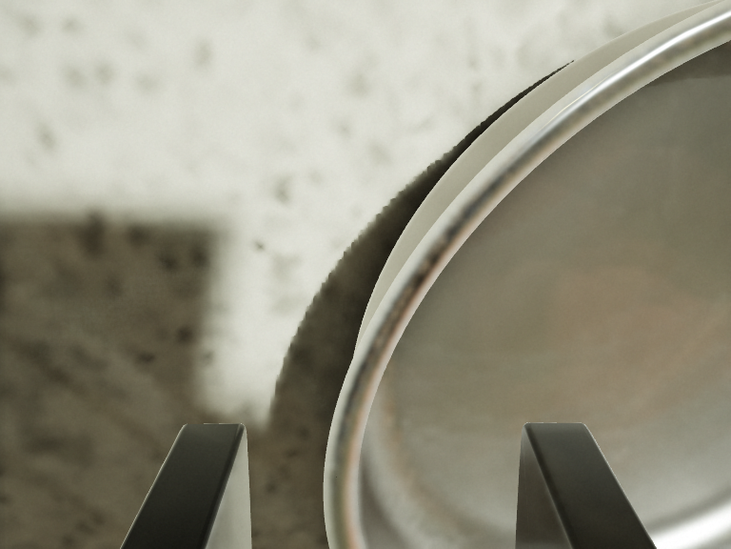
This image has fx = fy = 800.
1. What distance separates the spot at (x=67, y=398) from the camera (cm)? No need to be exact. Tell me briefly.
About 12cm from the camera.
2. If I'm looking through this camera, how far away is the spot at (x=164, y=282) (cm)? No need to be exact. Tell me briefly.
It's 11cm away.
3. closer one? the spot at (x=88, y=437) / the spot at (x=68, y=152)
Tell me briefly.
the spot at (x=68, y=152)
